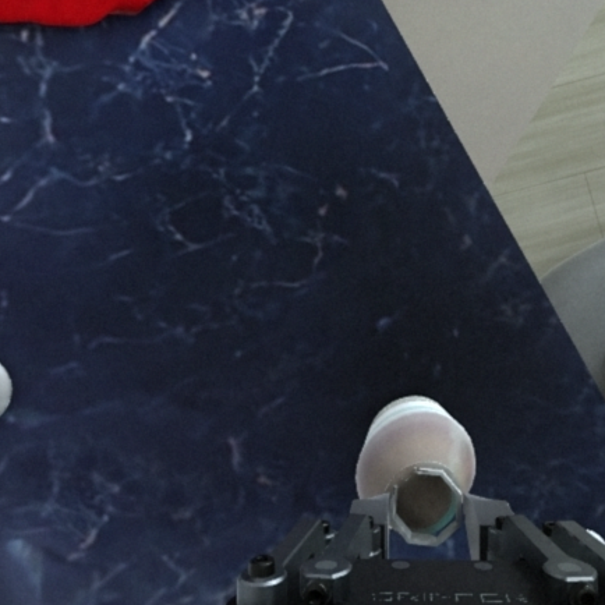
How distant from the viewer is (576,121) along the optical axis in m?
1.11

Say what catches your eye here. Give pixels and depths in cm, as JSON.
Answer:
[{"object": "water bottle", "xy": [414, 443], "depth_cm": 24.4}]

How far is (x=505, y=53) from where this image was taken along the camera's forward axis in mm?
1151

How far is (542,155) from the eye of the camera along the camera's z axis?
3.669ft

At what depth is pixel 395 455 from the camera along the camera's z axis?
24.4 centimetres

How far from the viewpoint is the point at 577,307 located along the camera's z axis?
0.84m
